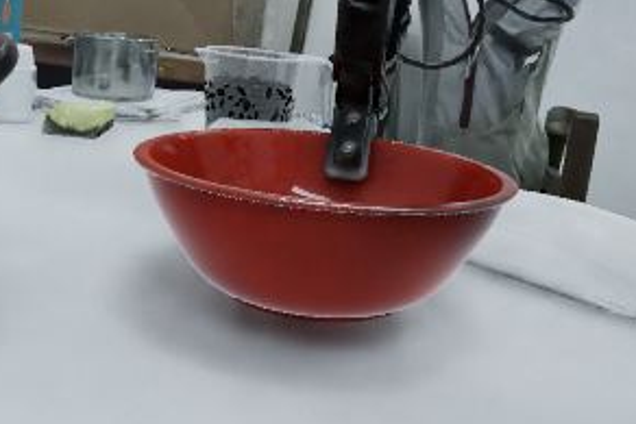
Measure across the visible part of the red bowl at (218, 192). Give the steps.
True size ~ 12.1 cm
Edge pixels: (159, 208), (478, 245)
Size in the image = sqrt((478 - 159)**2 + (245 - 208)**2) = 321 px
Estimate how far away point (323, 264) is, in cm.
24.6
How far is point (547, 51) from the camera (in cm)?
97.2
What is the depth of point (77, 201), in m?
0.434
